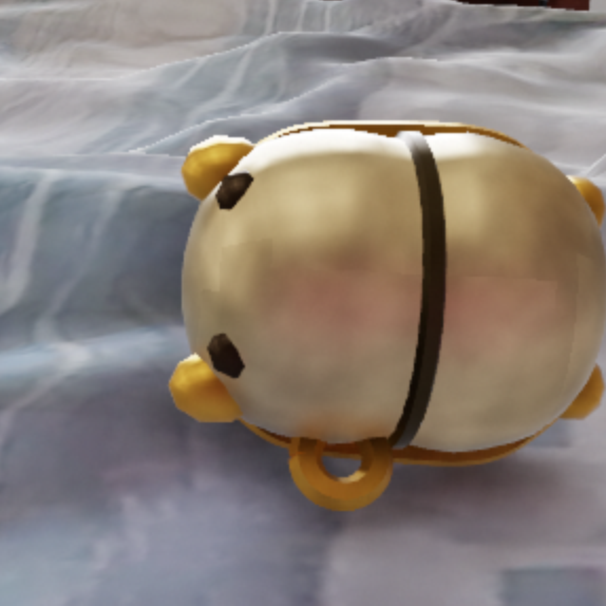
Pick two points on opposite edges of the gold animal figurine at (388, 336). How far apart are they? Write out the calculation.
True size ≈ 3.9 cm
Endpoints: (388, 120), (388, 485)
Size in the image = 485 - 120 = 365 px
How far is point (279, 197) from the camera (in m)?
0.116
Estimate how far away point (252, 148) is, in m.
0.125
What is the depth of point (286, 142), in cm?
12.4
